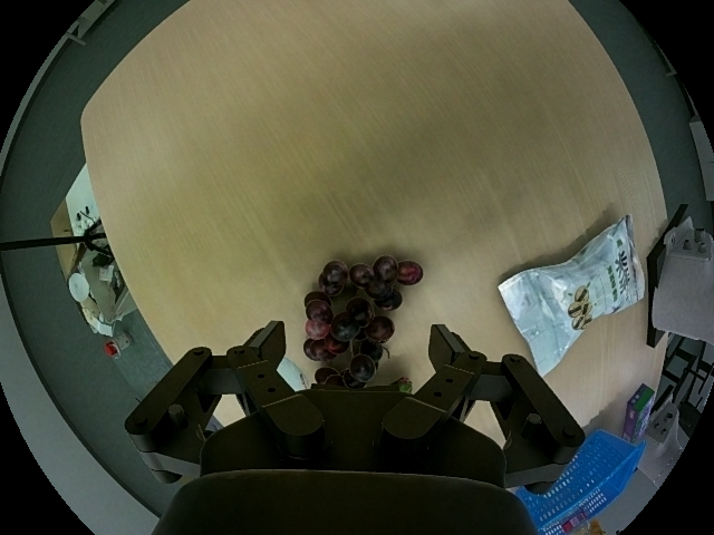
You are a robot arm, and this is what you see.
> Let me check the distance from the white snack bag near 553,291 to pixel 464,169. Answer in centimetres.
13.3
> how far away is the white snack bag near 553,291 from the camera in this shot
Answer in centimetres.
18.2
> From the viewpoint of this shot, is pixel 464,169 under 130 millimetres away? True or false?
false
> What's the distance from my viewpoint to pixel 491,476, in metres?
0.041
